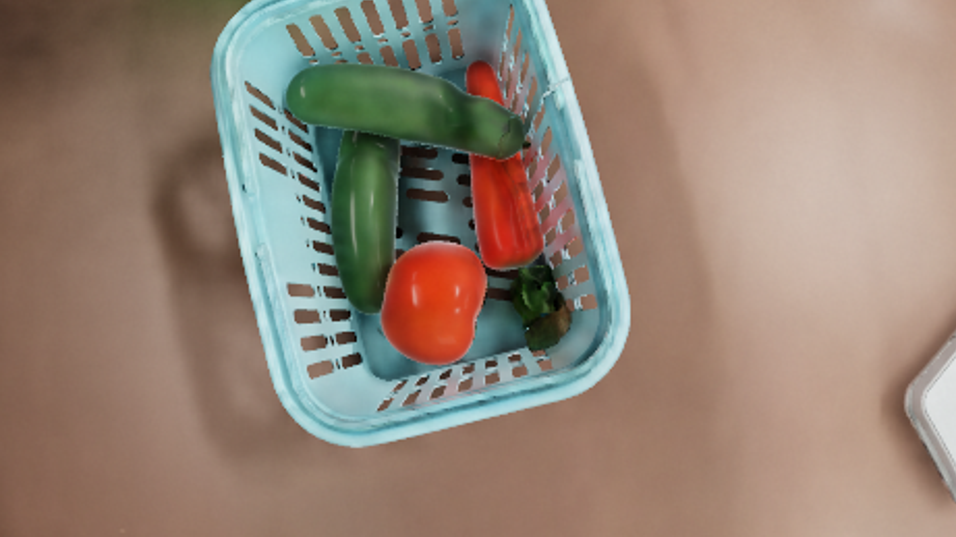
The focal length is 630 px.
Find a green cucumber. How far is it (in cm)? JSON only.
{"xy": [432, 112], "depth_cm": 39.0}
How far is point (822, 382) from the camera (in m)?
0.465
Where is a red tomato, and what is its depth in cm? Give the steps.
Location: (436, 303)
Opposite edges: (415, 360), (450, 242)
Size in the image = sqrt((450 - 415)^2 + (360 - 242)^2) = 123 px
Actual size: about 8.0 cm
Depth = focal length * actual size / size in the image = 630 * 8.0 / 123 = 41.0 cm
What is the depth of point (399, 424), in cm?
33.4
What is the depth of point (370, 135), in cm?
42.7
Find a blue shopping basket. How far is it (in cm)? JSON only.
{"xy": [341, 407], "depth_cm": 35.7}
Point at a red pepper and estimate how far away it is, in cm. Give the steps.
Location: (500, 229)
Opposite edges: (483, 259), (542, 240)
Size in the image = sqrt((542 - 483)^2 + (259 - 240)^2) = 62 px
Actual size: about 4.4 cm
Depth = focal length * actual size / size in the image = 630 * 4.4 / 62 = 44.7 cm
